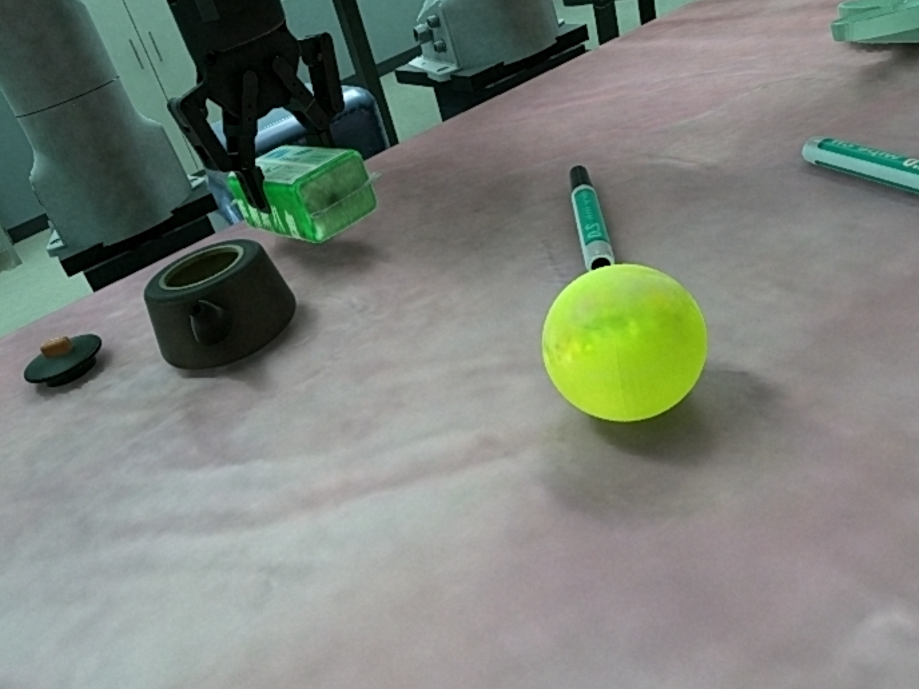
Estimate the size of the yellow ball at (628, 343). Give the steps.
Actual size ≈ 6.4 cm
Edges: (542, 343), (706, 343)
Size in the image = 706 − 542 = 164 px
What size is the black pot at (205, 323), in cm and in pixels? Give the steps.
Actual size ≈ 9.2 cm
Edges: (155, 336), (280, 274)
Size in the image = √((280 − 155)² + (336 − 274)²) = 140 px
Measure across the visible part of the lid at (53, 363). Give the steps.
Actual size ≈ 5.9 cm
Edges: (24, 373), (100, 348)
Size in the image = √((100 − 24)² + (373 − 348)²) = 80 px
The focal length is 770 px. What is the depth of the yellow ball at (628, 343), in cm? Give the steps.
Distance = focal length × actual size ÷ size in the image = 770 × 6.4 ÷ 164 = 30.0 cm
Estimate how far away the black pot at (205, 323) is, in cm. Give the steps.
Distance = focal length × actual size ÷ size in the image = 770 × 9.2 ÷ 140 = 50.6 cm
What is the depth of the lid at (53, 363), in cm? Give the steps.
Distance = focal length × actual size ÷ size in the image = 770 × 5.9 ÷ 80 = 56.8 cm
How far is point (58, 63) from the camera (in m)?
0.726
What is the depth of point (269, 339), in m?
0.507
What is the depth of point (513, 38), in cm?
90.2
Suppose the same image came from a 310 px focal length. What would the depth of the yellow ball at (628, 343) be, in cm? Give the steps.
Distance = focal length × actual size ÷ size in the image = 310 × 6.4 ÷ 164 = 12.1 cm
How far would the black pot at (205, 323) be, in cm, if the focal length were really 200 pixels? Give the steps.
Distance = focal length × actual size ÷ size in the image = 200 × 9.2 ÷ 140 = 13.1 cm
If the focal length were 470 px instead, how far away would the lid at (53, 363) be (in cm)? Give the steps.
Distance = focal length × actual size ÷ size in the image = 470 × 5.9 ÷ 80 = 34.7 cm
